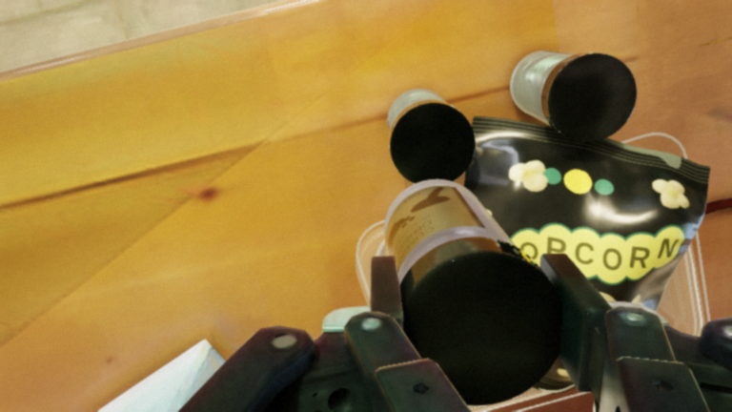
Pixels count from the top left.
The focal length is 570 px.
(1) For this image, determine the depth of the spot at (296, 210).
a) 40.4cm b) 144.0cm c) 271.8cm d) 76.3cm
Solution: a
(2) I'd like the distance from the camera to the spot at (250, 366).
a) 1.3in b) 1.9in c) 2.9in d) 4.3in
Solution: d
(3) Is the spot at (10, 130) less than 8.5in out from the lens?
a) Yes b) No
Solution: b
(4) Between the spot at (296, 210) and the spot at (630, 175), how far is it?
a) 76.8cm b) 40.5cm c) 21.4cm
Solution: c
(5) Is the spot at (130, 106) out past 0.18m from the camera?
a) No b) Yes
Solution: b
